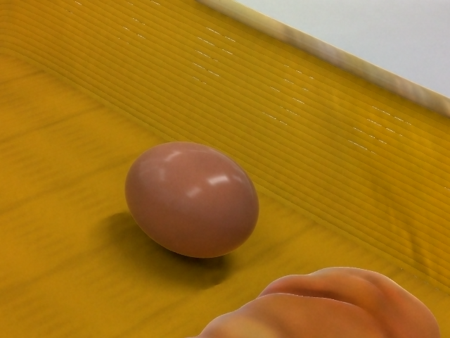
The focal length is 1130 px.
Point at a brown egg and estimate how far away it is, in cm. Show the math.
Position in the image: (193, 181)
Opposite edges: (125, 177), (257, 221)
Size in pixels = √((257 - 125)² + (221 - 177)²) = 139 px
True size ≈ 5.6 cm
Depth = focal length · true size / size in pixels = 1130 · 5.6 / 139 = 45.5 cm
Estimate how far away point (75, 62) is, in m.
0.578
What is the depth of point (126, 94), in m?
0.560
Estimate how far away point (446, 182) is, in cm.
48.2
